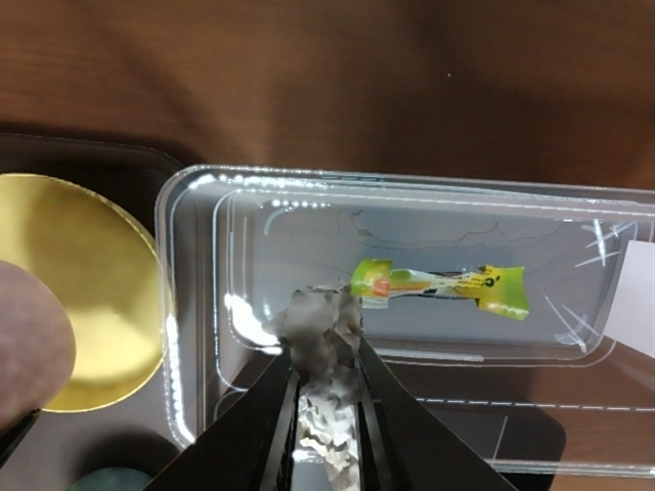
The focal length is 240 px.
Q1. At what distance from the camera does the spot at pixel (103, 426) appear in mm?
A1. 223 millimetres.

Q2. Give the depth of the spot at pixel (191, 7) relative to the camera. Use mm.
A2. 171 millimetres.

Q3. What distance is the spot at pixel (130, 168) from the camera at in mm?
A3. 184 millimetres.

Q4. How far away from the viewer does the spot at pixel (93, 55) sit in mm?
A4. 175 millimetres.

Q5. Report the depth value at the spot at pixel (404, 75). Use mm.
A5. 181 millimetres.

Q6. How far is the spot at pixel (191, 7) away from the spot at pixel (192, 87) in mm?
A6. 52 millimetres.

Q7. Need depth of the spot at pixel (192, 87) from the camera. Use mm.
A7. 180 millimetres.

